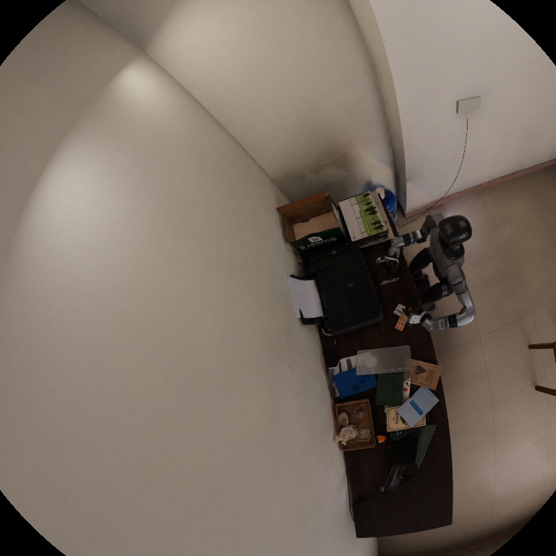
depth from camera for the light blue book at pixel (417, 412)
Report lengths in centimeters. Number only.

94.3

Distance of the green book at pixel (393, 386) from the lens? Report lengths in centimeters. Number only.

106.4

Between the cardboard box at pixel (337, 237) and the brown book at pixel (416, 375), which is at greater depth?

cardboard box

What is the depth value of the cardboard tray at pixel (363, 422)? Report lengths in centimeters. Number only.

110.3

Work out how far the black printer at pixel (346, 294) is from the camera's viewpoint. Report lengths in centimeters. Number only.

119.7

